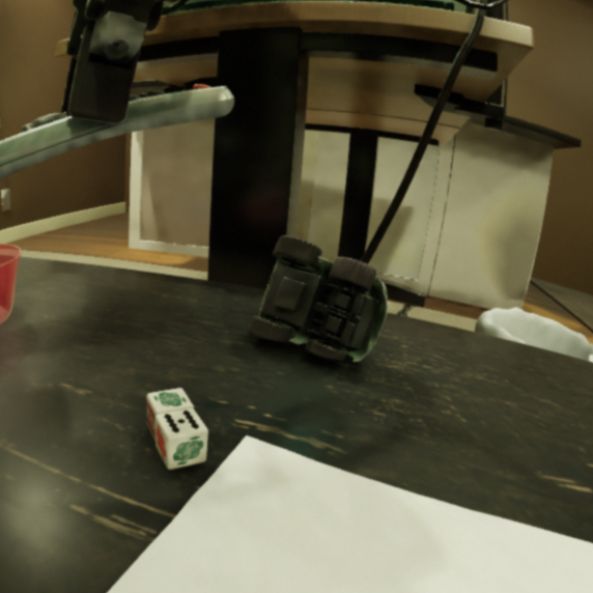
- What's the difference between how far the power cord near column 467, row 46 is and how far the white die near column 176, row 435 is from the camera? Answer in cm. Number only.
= 21.4
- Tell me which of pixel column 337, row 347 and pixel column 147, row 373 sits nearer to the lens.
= pixel column 147, row 373
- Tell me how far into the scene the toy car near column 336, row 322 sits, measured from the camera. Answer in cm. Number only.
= 24.7
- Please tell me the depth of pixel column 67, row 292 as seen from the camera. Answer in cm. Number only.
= 31.4
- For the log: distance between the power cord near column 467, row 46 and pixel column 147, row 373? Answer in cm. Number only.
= 40.8
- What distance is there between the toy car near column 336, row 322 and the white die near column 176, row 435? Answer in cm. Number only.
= 13.1
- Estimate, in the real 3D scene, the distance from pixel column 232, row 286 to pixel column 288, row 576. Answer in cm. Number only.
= 29.1
